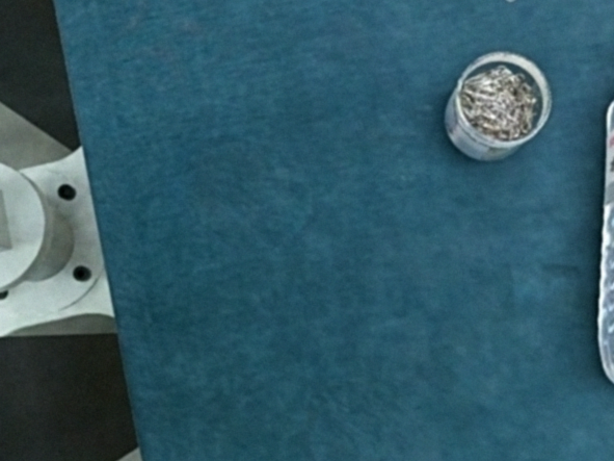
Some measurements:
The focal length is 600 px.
<question>How much further from the lens than the surface at x=116, y=312 is the surface at x=57, y=382? Use a full sentence.</question>
<answer>From the camera, the surface at x=57, y=382 is more distant than the surface at x=116, y=312 by 15.3 cm.</answer>
<question>Range to the surface at x=286, y=212? Tell me briefly.</question>
<answer>The surface at x=286, y=212 sits 40.3 cm from the camera.</answer>
<question>does the surface at x=186, y=181 sit further than 20 cm away from the lens
(yes/no)</question>
<answer>yes</answer>
<question>Determine whether the surface at x=170, y=242 is positioned at a distance of less than 90 cm from the camera. (yes/no)</question>
<answer>yes</answer>
<question>distance between the surface at x=116, y=312 and the surface at x=186, y=181? Use a full sentence.</question>
<answer>The 3D distance between the surface at x=116, y=312 and the surface at x=186, y=181 comes to 9.8 cm.</answer>
<question>What's the range from the camera to the surface at x=348, y=138? Use a full sentence.</question>
<answer>The distance between the camera and the surface at x=348, y=138 comes out to 41.0 cm.</answer>
